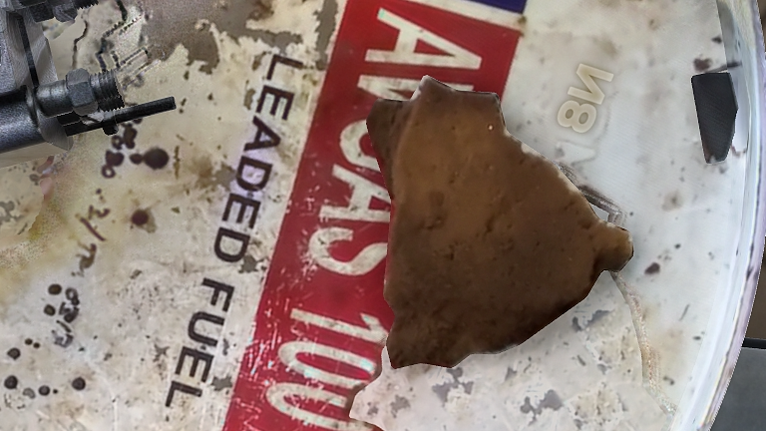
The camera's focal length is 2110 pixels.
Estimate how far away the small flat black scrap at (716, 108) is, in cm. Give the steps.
Physical size ≈ 3.1 cm
Edges: (711, 72), (725, 158)
Apparent size = √((725 − 711)² + (158 − 72)²) = 87 px
Distance from the camera = focal length × physical size ÷ apparent size = 2110 × 3.1 ÷ 87 = 75.2 cm
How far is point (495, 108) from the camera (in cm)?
74.9
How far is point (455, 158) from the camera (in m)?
0.743
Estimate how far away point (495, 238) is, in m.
0.742
